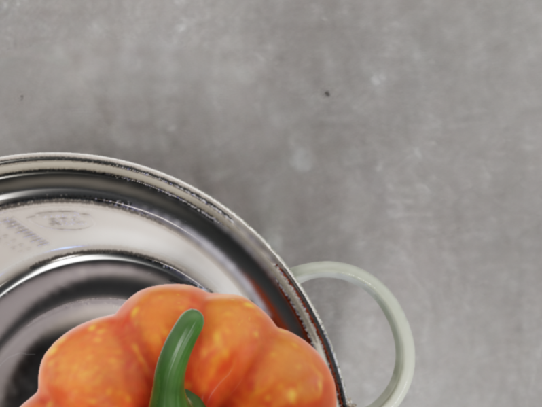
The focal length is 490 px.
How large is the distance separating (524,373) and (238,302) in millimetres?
283

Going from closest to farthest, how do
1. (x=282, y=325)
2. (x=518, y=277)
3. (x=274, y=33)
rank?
(x=282, y=325) → (x=518, y=277) → (x=274, y=33)

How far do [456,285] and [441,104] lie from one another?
5.21 inches

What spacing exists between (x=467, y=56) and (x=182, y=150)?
0.226m

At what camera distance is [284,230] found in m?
0.335

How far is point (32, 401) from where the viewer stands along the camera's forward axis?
0.099 metres

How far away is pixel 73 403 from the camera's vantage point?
0.306 ft

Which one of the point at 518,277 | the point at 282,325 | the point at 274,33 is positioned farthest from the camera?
the point at 274,33

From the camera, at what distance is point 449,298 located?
32.9 centimetres

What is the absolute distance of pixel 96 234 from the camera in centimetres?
25.4

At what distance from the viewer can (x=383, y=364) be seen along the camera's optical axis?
31.4 cm

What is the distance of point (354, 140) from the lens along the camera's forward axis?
35.8cm

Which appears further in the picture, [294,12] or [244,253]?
[294,12]

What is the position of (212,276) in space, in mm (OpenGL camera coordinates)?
(-29, -37, -244)

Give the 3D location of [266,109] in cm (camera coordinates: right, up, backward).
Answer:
(-0.4, 6.9, -36.1)

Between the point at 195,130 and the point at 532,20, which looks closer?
the point at 195,130

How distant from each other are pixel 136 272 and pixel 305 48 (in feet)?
0.697

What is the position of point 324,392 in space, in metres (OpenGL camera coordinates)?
(0.011, -0.040, -0.103)

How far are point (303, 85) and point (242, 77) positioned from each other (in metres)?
0.046

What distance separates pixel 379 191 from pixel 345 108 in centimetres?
6.7

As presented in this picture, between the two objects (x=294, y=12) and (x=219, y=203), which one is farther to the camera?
(x=294, y=12)

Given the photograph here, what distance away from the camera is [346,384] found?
309 mm

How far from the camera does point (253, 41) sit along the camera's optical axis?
376 mm
